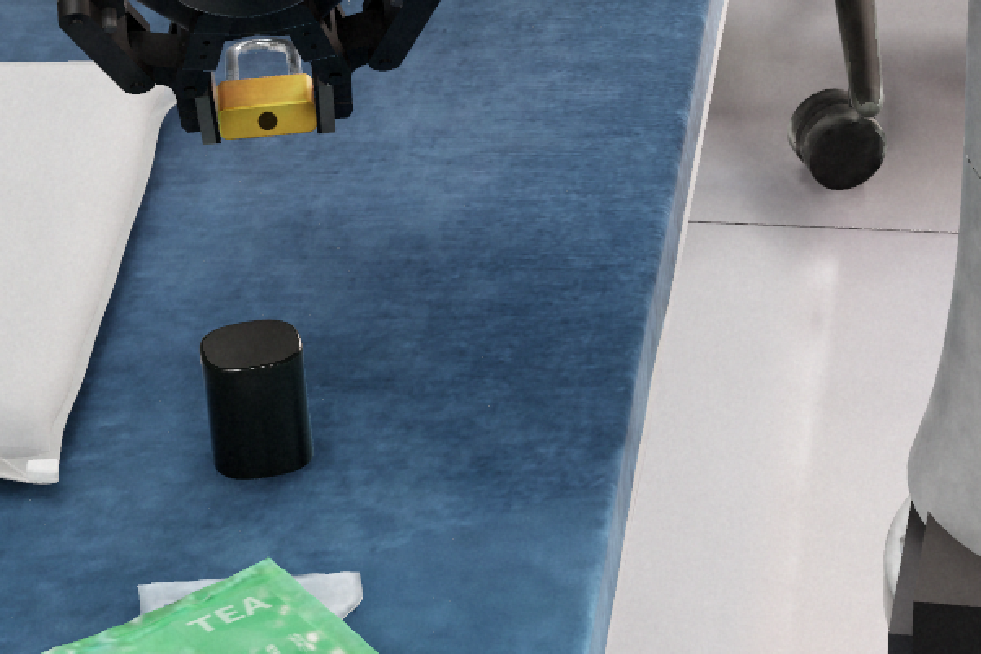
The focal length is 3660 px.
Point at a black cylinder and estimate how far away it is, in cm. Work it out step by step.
Pixel: (241, 423)
Edges: (248, 322), (265, 477)
Span in pixels = √((265 − 248)² + (477 − 322)²) = 156 px
True span ≈ 5.8 cm
Depth = focal length × true span / span in pixels = 3660 × 5.8 / 156 = 136.1 cm
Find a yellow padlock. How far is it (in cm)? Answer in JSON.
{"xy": [275, 116], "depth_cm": 131.7}
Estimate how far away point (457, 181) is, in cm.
150.6
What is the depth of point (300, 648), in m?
1.245
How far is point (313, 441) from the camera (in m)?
1.368
